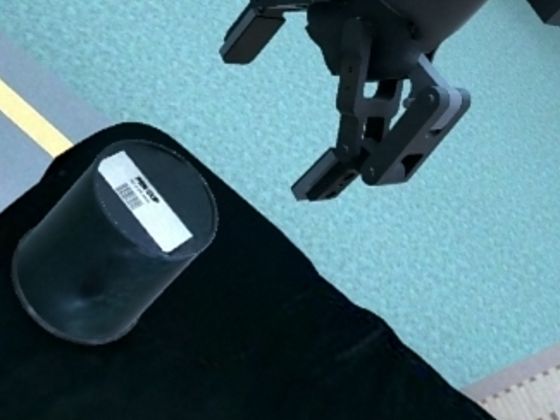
- Determine whether point column 4, row 243 is positioned farther from the camera than point column 311, row 16.
A. No
B. Yes
- B.
- Does point column 335, row 162 sit beyond the 60 centimetres mark from the camera?
A. Yes
B. No
- B.
- I need to know which of point column 350, row 350 and point column 19, row 264 is farther from the camera.
A. point column 19, row 264
B. point column 350, row 350
- B.
- quick q: point column 333, row 398 under 110 centimetres from the cam?
A. Yes
B. No
- A.
- Next, the distance between point column 335, row 162 and point column 19, row 264.
A. 10.0 centimetres
B. 21.8 centimetres
- B.
- Distance between point column 4, row 243 and point column 311, row 16 please
A. 40.5 centimetres
B. 24.8 centimetres
C. 9.3 centimetres
D. 15.2 centimetres
- B.
